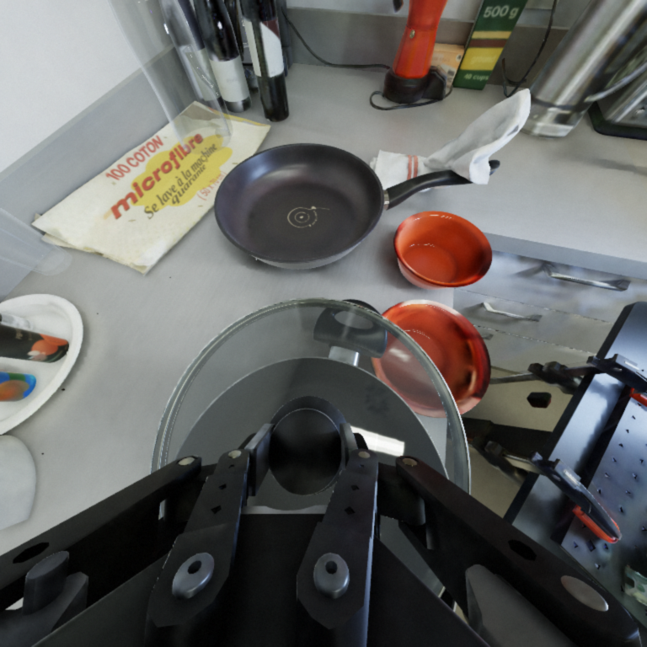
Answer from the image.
the white towel at (486, 133) camera depth ... 30 centimeters
camera range to the dark frying pan at (298, 190) ... 44 centimeters
further back: the green coffee package at (489, 41) or the spot at (18, 77) ... The green coffee package at (489, 41)
